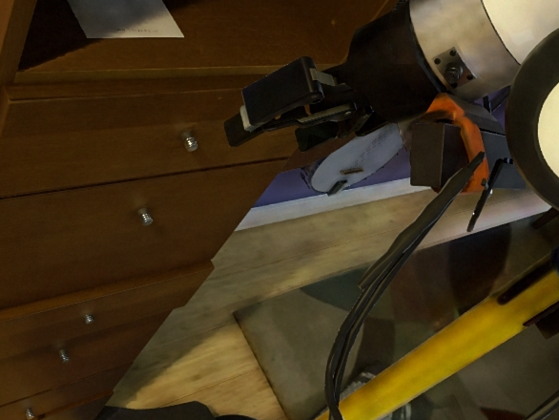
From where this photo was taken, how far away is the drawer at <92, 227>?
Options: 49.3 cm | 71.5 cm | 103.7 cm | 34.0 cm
71.5 cm

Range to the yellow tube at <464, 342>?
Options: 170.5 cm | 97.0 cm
97.0 cm

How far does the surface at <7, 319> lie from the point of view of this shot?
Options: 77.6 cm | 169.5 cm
77.6 cm

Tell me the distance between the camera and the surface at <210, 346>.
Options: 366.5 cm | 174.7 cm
174.7 cm

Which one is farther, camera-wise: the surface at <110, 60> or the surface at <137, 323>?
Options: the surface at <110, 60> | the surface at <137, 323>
the surface at <137, 323>

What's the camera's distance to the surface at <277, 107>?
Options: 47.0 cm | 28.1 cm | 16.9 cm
47.0 cm

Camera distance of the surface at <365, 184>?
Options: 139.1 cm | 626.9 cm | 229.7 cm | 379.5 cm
229.7 cm

